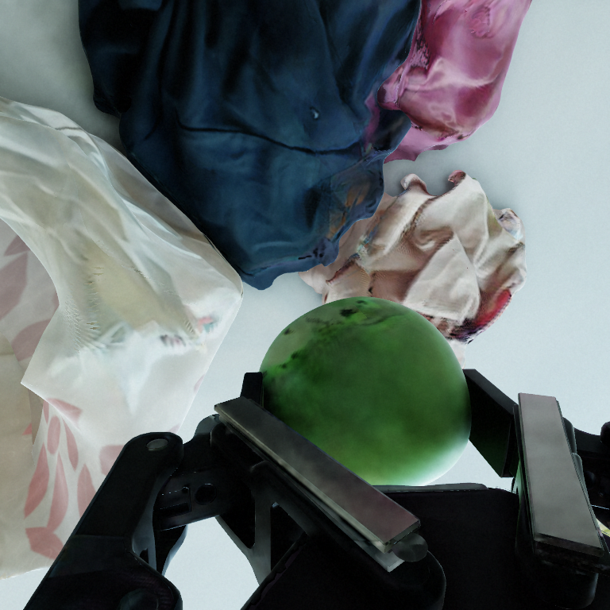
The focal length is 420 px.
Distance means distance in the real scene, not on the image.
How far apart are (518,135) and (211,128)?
0.289m

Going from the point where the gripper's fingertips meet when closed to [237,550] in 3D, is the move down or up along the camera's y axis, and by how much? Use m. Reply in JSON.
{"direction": "down", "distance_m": 0.270}

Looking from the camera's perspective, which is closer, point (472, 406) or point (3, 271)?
point (472, 406)

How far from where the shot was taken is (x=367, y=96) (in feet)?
0.903

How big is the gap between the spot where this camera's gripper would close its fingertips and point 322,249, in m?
0.182

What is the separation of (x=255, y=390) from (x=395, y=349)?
0.048 m

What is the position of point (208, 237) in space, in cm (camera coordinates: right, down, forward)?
(-8.1, -5.6, 35.0)

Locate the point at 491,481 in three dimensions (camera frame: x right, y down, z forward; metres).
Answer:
(0.262, 0.248, 0.588)

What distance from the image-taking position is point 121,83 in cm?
27.2

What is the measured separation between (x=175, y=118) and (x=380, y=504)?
268 mm

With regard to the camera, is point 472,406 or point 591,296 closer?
point 472,406

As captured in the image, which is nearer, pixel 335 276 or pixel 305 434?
pixel 305 434

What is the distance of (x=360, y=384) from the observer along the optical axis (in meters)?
0.127

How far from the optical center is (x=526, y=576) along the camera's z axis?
0.222ft

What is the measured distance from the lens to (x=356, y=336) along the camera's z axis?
0.135 m

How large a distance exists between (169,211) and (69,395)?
15.8cm

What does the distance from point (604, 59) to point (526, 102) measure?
0.083 metres

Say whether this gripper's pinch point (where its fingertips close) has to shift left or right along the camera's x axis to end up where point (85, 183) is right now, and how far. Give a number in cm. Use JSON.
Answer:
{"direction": "left", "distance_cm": 11.8}

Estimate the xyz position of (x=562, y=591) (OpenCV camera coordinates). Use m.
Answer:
(0.040, 0.044, 0.064)

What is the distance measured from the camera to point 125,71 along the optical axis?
26.7cm

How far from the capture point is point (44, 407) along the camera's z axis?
29.8cm

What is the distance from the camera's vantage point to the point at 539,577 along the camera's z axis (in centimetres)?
6.6

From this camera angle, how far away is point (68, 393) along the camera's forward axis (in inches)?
8.47

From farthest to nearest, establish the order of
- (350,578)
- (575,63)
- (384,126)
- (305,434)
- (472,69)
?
(575,63), (472,69), (384,126), (305,434), (350,578)

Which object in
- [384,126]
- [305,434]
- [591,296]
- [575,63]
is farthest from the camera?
[591,296]

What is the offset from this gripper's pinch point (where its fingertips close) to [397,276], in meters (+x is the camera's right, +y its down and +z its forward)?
(0.062, -0.058, 0.207)

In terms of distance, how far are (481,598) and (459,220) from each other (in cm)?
35.3
